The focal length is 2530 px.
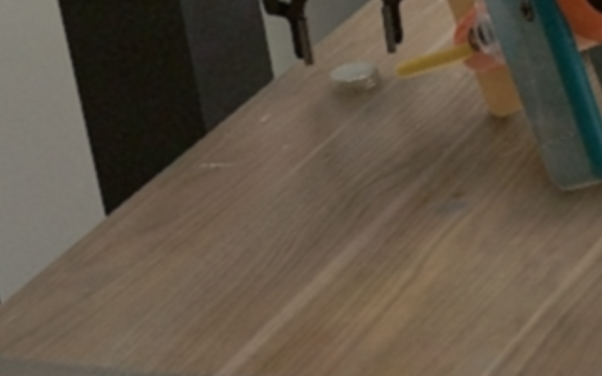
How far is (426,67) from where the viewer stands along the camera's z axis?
186.9cm

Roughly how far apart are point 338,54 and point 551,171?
1.200 ft

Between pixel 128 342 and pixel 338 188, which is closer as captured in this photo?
pixel 128 342

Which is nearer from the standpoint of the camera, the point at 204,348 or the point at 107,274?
the point at 204,348

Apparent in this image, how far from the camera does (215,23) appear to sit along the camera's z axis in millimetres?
2447

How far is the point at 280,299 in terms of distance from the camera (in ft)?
5.60

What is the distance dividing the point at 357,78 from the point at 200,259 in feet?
0.97

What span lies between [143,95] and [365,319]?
0.85 meters

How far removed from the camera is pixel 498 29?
5.912 feet

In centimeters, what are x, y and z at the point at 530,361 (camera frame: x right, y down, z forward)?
(14.2, 10.8, 156.5)

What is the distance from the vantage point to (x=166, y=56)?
2.42 m

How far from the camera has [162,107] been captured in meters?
2.45

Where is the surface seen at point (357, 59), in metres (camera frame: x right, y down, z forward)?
(0.047, -0.106, 2.094)

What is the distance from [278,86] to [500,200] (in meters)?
0.33

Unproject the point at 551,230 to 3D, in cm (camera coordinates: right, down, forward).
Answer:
(17.2, 2.9, 173.1)

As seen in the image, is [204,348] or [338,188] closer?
[204,348]

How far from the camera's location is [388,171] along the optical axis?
187.1 centimetres

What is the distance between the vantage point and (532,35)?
1743 mm

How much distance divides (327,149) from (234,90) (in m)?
0.56

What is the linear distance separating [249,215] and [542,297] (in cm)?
28.2

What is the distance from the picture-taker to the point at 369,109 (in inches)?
78.34
